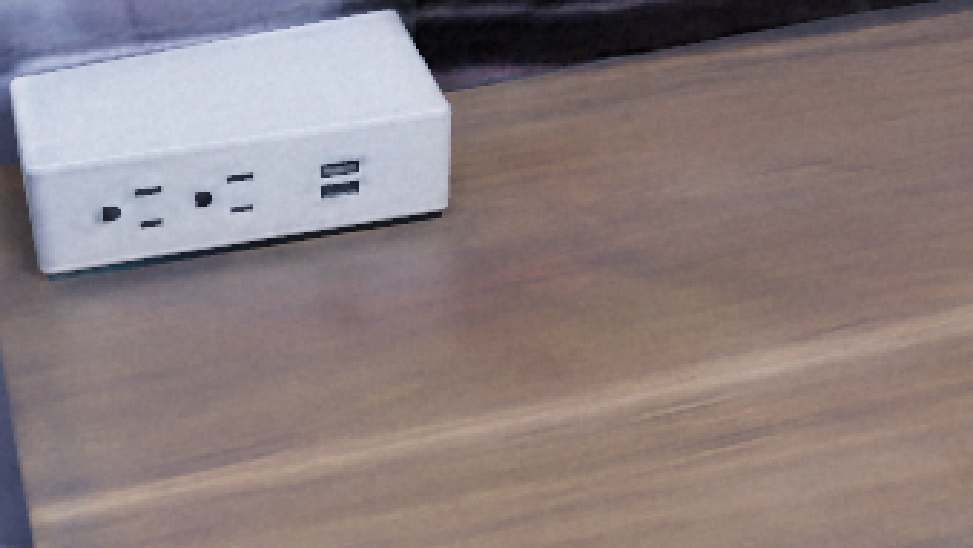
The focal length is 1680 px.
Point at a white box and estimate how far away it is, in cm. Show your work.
Pixel: (285, 116)
Edge pixels: (23, 179), (450, 108)
Span in pixels = √((450 − 23)² + (179 − 108)²) = 433 px
Physical span ≈ 13.9 cm
Depth = focal length × physical span ÷ span in pixels = 1680 × 13.9 ÷ 433 = 53.9 cm
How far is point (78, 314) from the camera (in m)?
0.540
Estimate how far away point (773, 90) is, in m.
0.661
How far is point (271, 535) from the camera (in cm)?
46.9
